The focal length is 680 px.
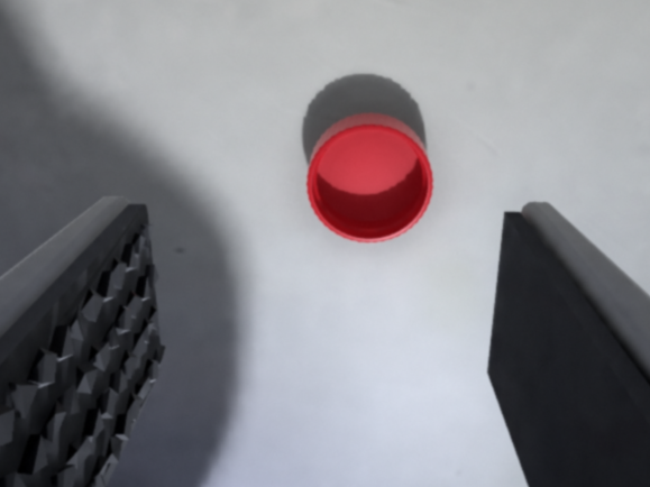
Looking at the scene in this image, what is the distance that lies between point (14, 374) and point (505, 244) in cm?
5.8

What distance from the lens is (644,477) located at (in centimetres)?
4.6

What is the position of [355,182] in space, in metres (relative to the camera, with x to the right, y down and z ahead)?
(0.008, -0.016, 0.173)

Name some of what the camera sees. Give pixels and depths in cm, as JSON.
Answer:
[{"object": "red plastic bottle cap", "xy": [357, 163], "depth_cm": 17.1}]

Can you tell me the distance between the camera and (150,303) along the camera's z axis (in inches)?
3.60

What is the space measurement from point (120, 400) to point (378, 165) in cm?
10.6

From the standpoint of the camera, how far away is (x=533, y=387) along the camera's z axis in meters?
0.072

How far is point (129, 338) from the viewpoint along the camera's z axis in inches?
3.23

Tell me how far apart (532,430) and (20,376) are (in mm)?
51

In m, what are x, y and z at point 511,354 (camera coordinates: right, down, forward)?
(0.023, 0.013, 0.082)

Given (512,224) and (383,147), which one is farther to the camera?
(383,147)

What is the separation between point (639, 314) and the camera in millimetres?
57

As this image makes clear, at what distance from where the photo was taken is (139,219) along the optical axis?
0.282 ft

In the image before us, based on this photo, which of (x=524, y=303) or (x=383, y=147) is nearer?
(x=524, y=303)

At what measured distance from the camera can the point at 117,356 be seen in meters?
0.078

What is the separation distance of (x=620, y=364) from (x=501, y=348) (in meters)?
0.035

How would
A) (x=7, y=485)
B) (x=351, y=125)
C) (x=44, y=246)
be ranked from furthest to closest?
(x=351, y=125) → (x=44, y=246) → (x=7, y=485)

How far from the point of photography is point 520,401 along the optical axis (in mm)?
78
